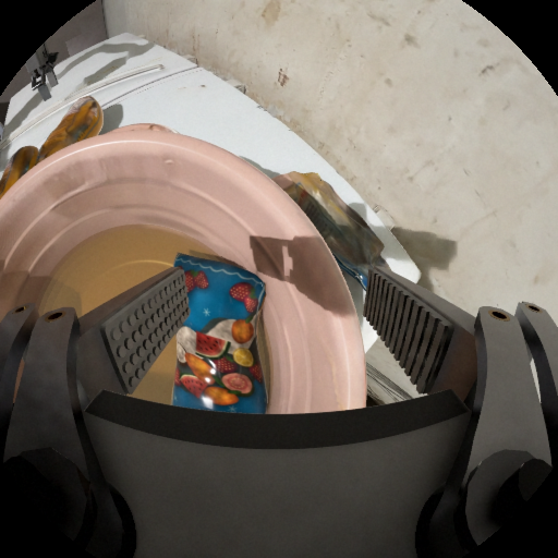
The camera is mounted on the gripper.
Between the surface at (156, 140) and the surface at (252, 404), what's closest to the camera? The surface at (156, 140)
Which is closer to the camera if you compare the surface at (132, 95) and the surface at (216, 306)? The surface at (216, 306)
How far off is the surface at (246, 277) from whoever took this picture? 21.3 cm
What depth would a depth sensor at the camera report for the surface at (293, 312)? 18.5 cm
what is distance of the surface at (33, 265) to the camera 15.9 cm
